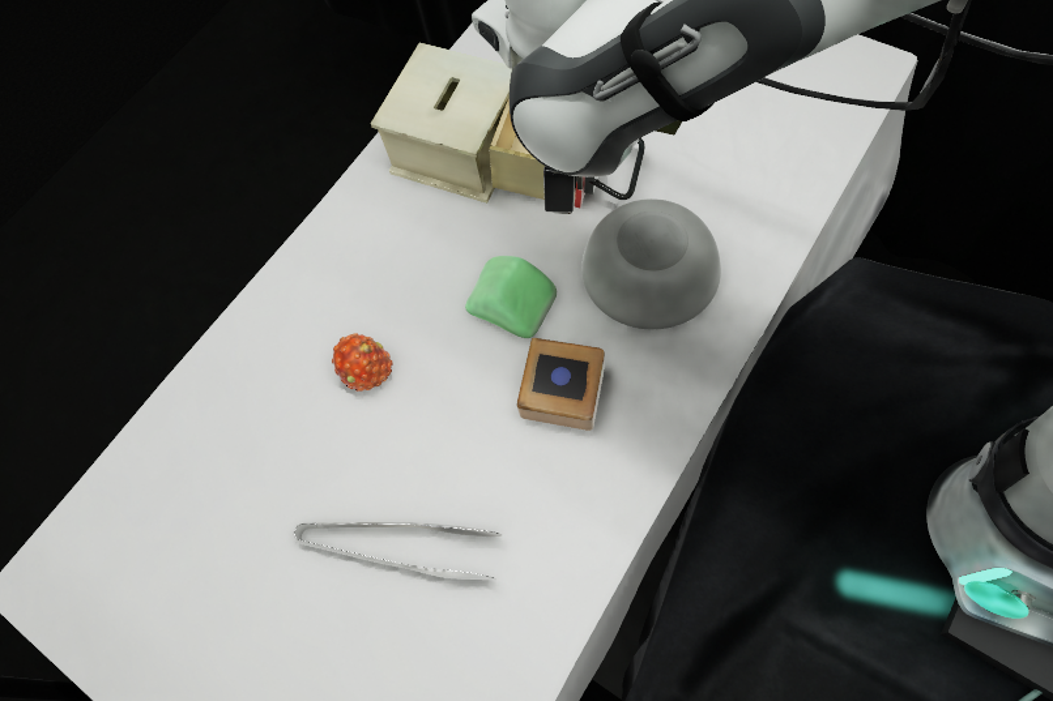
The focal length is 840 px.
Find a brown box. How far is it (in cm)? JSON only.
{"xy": [576, 375], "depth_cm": 94.5}
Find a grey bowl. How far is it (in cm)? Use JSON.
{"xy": [630, 268], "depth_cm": 97.3}
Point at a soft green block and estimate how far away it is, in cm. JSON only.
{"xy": [502, 298], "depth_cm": 98.4}
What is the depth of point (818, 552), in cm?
80.9
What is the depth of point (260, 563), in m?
0.930
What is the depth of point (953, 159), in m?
1.514
